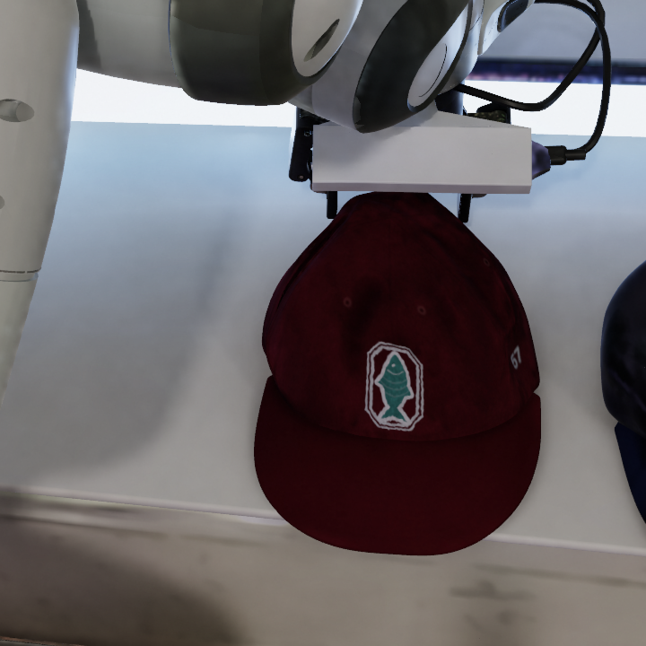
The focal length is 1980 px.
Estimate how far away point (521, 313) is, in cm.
133.7
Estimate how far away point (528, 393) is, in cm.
131.5
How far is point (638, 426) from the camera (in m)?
1.276
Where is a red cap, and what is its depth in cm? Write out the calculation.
Pixel: (405, 444)
Opposite edges: (268, 363), (539, 383)
Size in pixels = √((539 − 268)² + (383 − 363)²) = 272 px
Real size ≈ 18.1 cm
Depth = focal length × real size / size in pixels = 1980 × 18.1 / 272 = 131.8 cm
